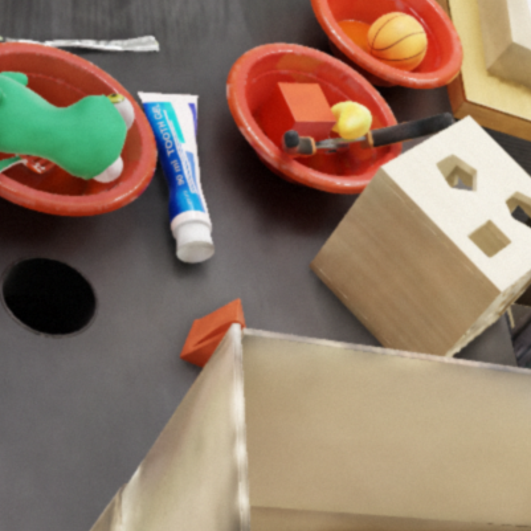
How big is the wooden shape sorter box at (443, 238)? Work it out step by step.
True size ≈ 19.3 cm
Opposite edges: (360, 321), (517, 165)
Size in pixels = √((517 − 360)² + (321 − 165)²) = 221 px
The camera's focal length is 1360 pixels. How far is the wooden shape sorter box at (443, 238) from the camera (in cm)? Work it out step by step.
Distance = focal length × true size ÷ size in pixels = 1360 × 19.3 ÷ 221 = 118.8 cm
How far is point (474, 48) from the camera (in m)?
1.483
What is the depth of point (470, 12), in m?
1.522
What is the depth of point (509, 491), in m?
0.738
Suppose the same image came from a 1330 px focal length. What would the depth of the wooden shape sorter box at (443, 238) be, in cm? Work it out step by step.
Distance = focal length × true size ÷ size in pixels = 1330 × 19.3 ÷ 221 = 116.1 cm
